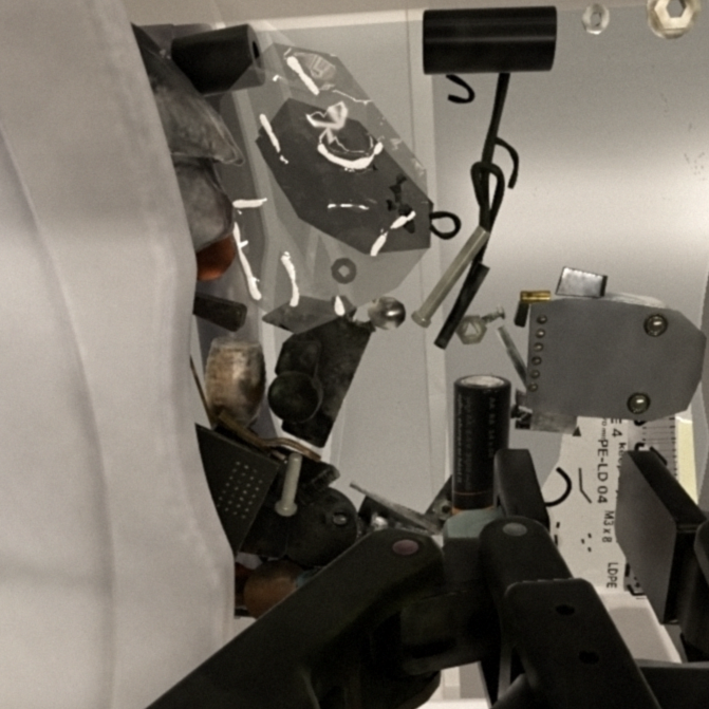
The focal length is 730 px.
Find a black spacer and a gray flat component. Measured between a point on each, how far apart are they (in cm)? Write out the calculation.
Black spacer: pixel (510, 40), depth ≈ 14.7 cm
Gray flat component: pixel (586, 342), depth ≈ 16.4 cm
Offset across the image ≈ 6.2 cm
Depth offset = 16.4 - 14.7 = 1.7 cm
Total distance = √(offset across the image² + depth offset²) = √(6.2² + 1.7²) = 6.4 cm
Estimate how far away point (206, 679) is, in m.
0.086
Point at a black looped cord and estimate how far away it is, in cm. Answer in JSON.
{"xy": [483, 167], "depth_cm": 16.2}
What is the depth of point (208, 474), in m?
0.175
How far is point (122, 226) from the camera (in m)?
0.115
